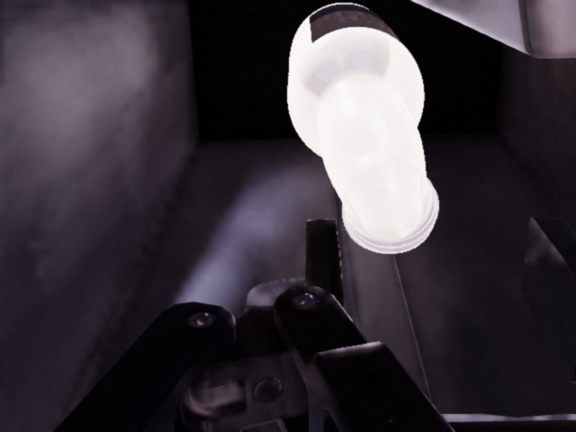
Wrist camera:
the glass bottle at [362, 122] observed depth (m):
0.218
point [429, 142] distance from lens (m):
0.411
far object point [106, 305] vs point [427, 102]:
point [427, 102]
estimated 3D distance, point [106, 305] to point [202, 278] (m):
0.044
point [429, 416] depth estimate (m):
0.087
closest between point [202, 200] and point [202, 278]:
point [202, 278]
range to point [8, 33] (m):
0.170
